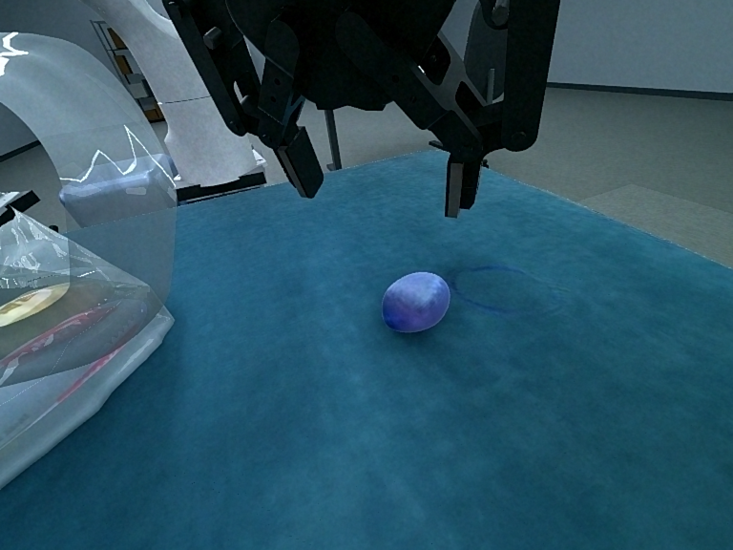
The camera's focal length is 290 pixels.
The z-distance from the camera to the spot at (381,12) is 90 millimetres.
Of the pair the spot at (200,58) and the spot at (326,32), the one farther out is the spot at (200,58).
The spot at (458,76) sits 113 millimetres from the camera.
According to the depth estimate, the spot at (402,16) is 89 millimetres from the camera.
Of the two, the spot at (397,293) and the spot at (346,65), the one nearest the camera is the spot at (346,65).
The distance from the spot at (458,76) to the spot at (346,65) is 43 millimetres.
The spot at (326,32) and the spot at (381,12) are 21 millimetres apart.
